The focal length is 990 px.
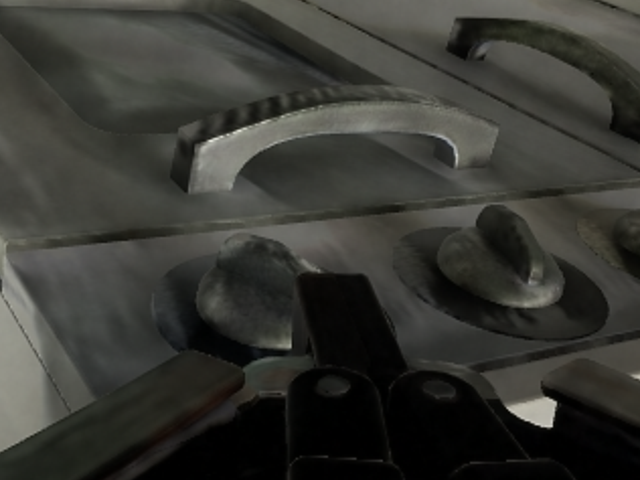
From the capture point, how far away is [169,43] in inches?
17.67

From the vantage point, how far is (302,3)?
54.6 centimetres

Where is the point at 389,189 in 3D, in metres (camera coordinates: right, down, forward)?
(0.022, -0.017, 0.326)

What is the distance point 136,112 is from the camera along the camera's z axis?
0.364 meters

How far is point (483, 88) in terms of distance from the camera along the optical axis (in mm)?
457

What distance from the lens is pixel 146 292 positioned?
0.788ft

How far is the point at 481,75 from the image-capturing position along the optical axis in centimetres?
47.5

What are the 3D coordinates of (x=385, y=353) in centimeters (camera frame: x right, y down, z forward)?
(0.9, 1.6, 14.2)

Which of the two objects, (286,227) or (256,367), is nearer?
(256,367)

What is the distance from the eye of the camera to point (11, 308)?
0.798 ft

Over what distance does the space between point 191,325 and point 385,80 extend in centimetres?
23.0

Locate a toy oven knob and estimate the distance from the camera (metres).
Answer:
(495,266), 0.274 metres

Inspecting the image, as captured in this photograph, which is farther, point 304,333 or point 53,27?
point 53,27

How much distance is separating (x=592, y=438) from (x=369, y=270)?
155 millimetres

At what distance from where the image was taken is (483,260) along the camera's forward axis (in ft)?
0.903

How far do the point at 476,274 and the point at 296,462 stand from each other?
0.172 m

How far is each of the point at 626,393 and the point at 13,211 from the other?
7.12 inches
